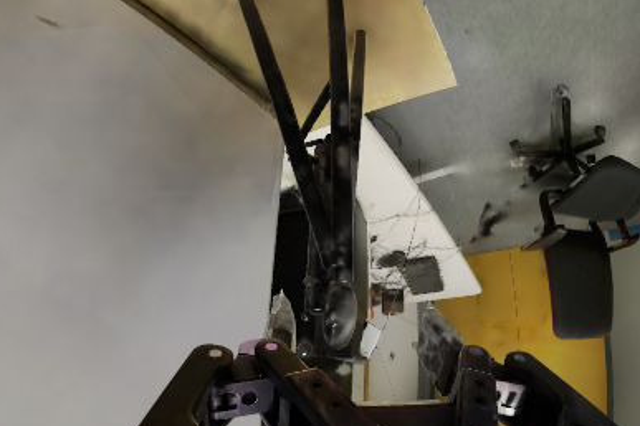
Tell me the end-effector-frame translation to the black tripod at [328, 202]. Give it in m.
left: 0.012 m, up: 0.055 m, forward: 0.032 m
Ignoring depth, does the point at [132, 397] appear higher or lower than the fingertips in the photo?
lower
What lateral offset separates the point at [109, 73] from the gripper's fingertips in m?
left: 0.137 m
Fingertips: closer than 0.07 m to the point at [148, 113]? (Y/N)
N
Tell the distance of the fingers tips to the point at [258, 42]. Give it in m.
0.157 m
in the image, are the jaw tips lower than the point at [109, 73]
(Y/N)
Y
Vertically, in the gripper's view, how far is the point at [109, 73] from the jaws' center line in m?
up: 0.135 m
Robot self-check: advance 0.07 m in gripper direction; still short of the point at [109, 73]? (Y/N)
N
